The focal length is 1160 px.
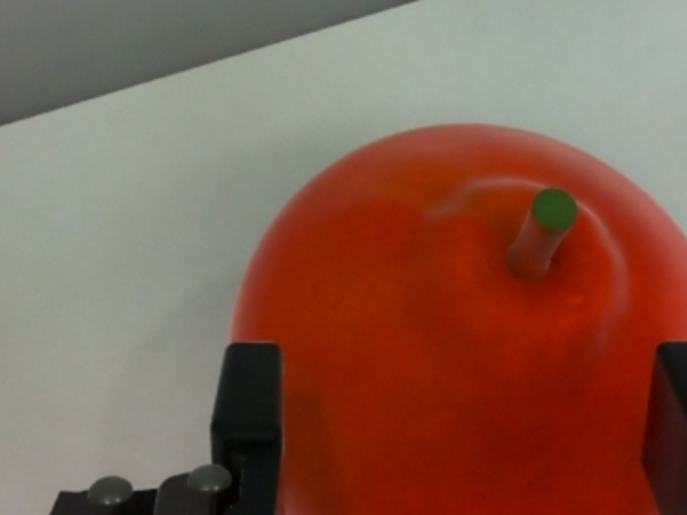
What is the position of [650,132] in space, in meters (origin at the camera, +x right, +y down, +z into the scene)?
(0.071, -0.029, 0.269)

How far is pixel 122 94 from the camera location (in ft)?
0.894

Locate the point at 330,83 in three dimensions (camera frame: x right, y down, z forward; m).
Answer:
(-0.003, -0.041, 0.274)

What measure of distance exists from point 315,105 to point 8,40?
0.078 metres

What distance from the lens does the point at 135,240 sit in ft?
0.841

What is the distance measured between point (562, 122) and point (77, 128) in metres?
0.113

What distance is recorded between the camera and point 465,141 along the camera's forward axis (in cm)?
19.0

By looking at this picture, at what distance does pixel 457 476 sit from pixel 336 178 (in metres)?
0.054

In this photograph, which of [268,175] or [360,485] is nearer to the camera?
[360,485]

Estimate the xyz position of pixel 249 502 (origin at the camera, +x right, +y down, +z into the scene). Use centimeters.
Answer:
(-0.9, 2.5, 11.8)

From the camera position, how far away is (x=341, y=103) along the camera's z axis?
27.2 cm

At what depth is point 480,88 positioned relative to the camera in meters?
0.274

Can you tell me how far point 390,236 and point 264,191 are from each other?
9.2 centimetres

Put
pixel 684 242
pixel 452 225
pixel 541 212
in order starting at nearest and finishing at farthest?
pixel 541 212
pixel 452 225
pixel 684 242

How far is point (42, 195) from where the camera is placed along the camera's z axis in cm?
26.1

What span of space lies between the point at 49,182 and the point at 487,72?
0.346ft

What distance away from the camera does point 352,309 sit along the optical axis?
173 mm

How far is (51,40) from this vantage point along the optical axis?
0.288 m

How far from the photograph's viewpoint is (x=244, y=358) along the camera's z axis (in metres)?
0.140

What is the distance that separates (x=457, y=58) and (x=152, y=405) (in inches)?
4.29

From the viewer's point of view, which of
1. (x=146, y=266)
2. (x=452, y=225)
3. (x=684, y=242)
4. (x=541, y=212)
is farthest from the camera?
(x=146, y=266)

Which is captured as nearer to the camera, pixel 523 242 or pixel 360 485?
pixel 523 242

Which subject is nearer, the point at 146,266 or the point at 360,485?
the point at 360,485
